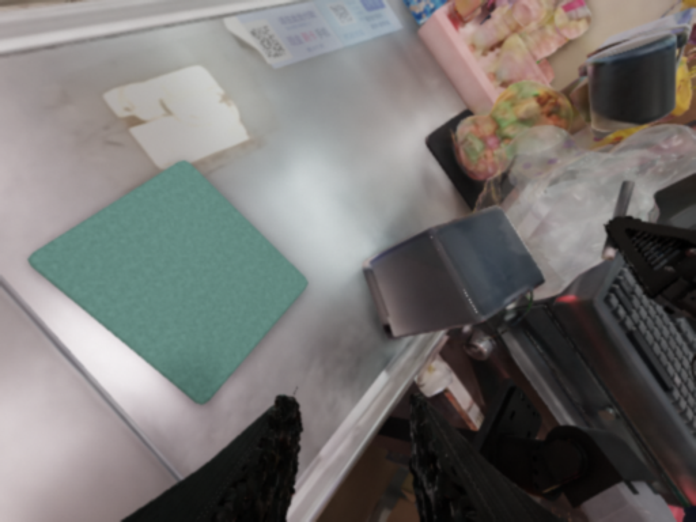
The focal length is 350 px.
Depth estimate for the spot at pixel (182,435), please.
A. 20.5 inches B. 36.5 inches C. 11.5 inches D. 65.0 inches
C
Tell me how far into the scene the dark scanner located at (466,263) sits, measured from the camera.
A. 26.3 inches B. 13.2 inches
B
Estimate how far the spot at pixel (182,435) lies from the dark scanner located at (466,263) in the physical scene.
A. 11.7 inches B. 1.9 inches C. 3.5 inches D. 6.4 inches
A
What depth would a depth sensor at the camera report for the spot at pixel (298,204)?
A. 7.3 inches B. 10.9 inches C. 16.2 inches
C
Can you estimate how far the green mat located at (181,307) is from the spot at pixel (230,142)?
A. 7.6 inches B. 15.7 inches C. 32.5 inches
A
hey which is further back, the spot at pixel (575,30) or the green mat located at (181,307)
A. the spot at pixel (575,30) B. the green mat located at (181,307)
A
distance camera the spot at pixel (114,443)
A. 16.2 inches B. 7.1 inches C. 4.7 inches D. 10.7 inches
D
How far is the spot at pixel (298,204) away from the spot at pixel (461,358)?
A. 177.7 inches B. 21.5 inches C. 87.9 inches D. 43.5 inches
B
